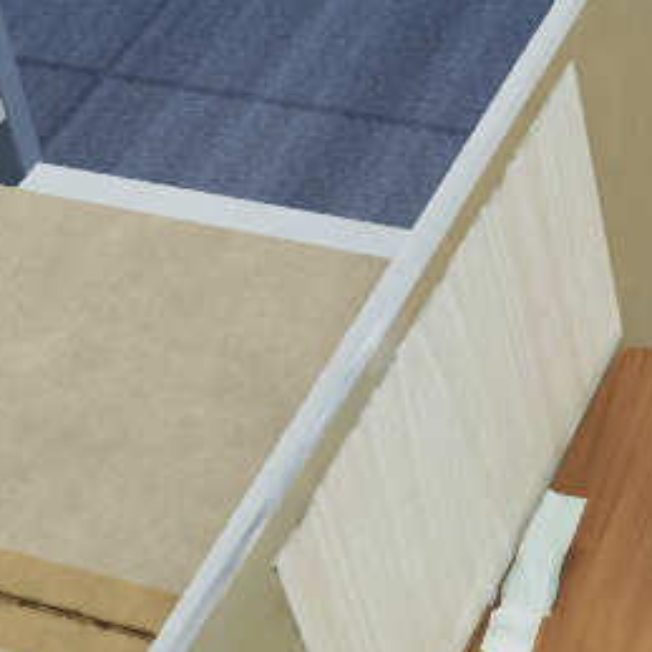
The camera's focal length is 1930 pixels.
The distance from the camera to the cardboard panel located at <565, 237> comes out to 83.7 cm.
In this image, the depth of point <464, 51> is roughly 237.0 cm.
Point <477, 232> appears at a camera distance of 75.3 cm.
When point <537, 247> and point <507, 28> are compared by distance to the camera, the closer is point <537, 247>.
